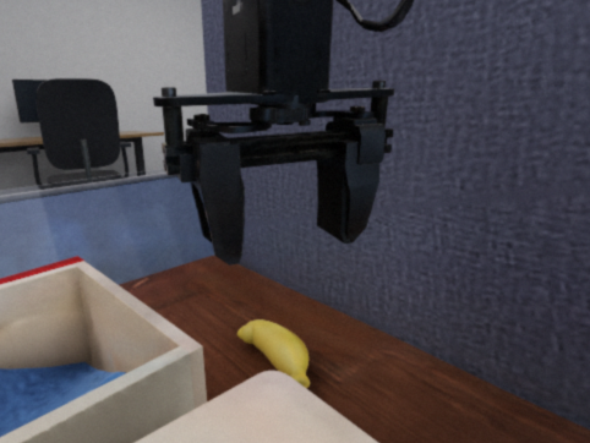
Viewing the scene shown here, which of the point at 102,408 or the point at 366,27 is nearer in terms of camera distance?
the point at 102,408

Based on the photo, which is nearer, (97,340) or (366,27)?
(366,27)

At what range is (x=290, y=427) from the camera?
0.077 meters

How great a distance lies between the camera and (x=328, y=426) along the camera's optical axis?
3.08 inches

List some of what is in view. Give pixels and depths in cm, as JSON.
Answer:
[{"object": "yellow banana", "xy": [294, 351], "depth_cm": 23.1}]

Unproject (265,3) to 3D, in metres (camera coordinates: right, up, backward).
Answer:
(-0.011, 0.073, -0.120)

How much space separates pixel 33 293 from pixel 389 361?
0.220 meters

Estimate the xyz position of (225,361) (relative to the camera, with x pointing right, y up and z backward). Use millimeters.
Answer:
(-49, -95, -250)

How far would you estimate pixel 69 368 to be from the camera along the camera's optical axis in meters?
0.188

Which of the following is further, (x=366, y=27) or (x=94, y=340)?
(x=94, y=340)

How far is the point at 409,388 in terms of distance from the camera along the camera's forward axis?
237 millimetres

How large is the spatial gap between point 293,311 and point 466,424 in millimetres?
142

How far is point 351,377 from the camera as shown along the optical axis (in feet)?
0.797

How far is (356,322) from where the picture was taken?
0.305 meters

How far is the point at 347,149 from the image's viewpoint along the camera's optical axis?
153 millimetres

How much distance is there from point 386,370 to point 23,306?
0.710ft

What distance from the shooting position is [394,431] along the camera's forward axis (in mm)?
206
